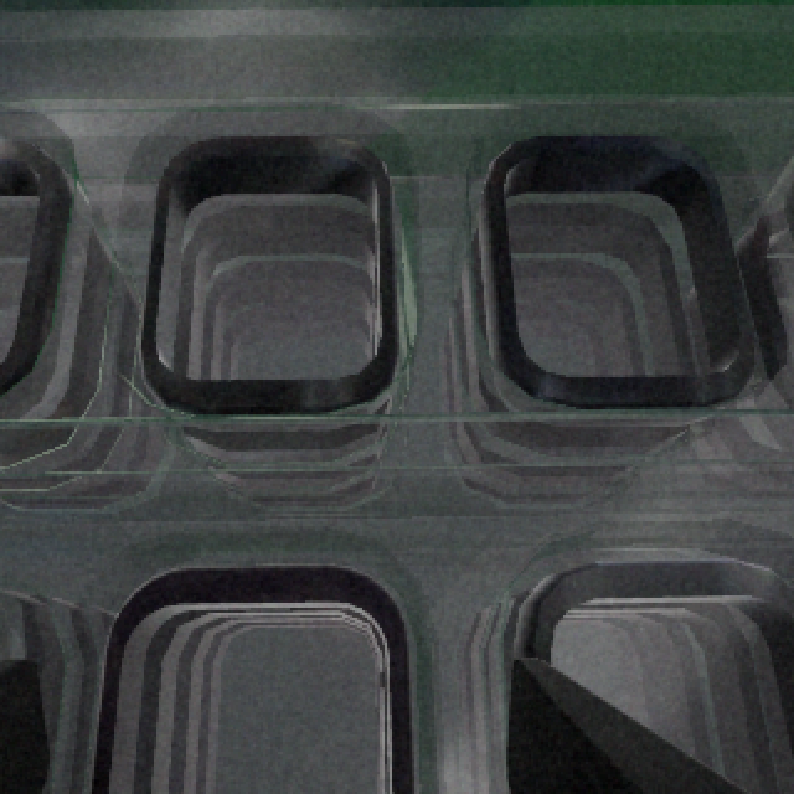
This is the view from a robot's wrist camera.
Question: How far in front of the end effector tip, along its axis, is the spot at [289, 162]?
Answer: 0.062 m

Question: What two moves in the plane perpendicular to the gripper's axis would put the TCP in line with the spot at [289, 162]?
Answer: left 0.004 m, then up 0.059 m

